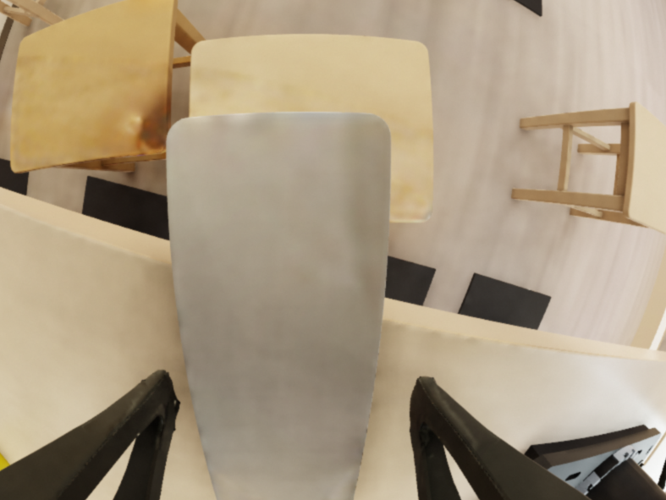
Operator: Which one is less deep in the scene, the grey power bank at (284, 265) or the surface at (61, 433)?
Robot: The grey power bank at (284, 265).
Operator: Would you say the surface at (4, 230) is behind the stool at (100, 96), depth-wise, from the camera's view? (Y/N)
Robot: N.
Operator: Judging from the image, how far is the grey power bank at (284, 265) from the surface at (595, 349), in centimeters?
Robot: 17.6 centimeters.
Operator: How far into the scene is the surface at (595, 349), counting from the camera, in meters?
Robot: 0.132 meters.
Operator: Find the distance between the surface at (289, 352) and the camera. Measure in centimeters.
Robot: 7.9 centimeters.
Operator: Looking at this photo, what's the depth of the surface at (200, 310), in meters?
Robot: 0.074 meters.
